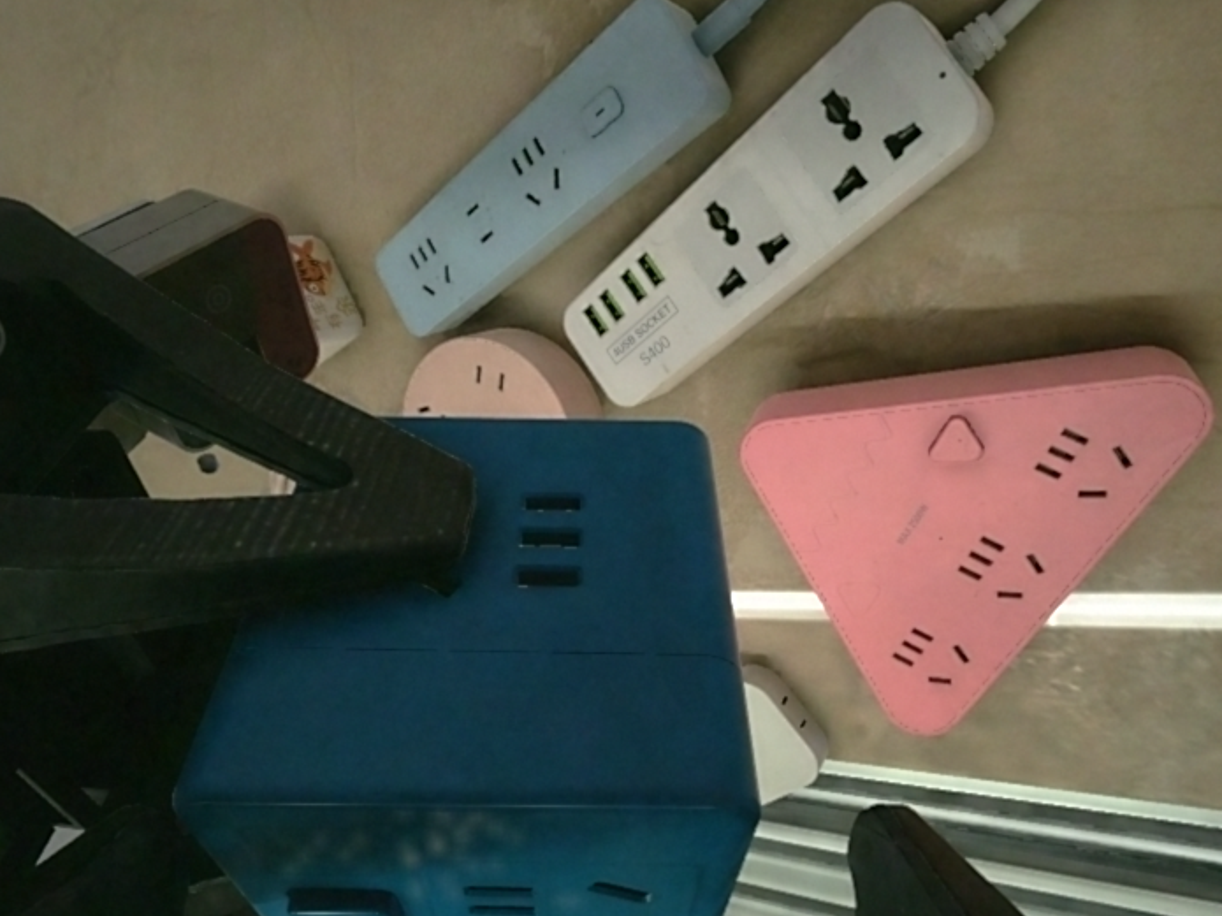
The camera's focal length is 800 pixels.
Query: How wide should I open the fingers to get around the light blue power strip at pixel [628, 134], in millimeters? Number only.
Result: 48
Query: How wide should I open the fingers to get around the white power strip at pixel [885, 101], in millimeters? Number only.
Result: 54
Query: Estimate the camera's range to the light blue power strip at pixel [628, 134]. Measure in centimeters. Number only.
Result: 28.9
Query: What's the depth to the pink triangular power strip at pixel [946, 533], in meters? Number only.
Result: 0.264
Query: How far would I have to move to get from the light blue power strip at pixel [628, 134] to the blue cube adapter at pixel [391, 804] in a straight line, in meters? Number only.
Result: 0.269
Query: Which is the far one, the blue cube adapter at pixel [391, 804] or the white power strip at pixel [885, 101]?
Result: white power strip
